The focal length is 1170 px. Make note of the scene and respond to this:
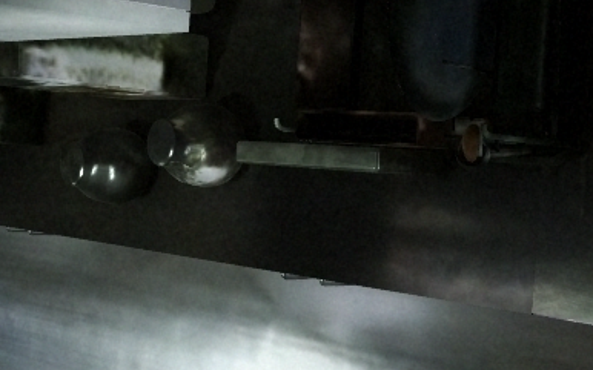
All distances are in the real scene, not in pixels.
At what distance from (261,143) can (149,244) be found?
0.454m

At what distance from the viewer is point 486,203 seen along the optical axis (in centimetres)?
142.1

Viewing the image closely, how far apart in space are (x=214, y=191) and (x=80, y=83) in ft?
0.898

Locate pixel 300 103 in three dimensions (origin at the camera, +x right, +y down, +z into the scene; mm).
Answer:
(5, -102, 1466)

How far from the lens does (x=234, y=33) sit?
5.802ft

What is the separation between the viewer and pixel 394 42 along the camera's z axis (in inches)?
45.61

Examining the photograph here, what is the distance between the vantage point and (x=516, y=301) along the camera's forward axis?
1.384 meters

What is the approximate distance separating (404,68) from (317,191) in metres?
0.483

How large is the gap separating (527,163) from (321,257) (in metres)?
0.374

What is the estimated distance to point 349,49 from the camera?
1.568 metres

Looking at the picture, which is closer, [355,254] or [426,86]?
[426,86]

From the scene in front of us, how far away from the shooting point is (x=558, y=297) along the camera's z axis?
1343 millimetres

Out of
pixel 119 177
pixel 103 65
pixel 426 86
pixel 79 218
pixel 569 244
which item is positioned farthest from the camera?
pixel 79 218

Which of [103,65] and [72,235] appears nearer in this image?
[103,65]

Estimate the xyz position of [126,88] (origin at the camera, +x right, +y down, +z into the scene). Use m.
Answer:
(-0.248, -0.141, 1.707)

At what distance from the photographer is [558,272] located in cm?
134.4

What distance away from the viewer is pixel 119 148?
1858 mm
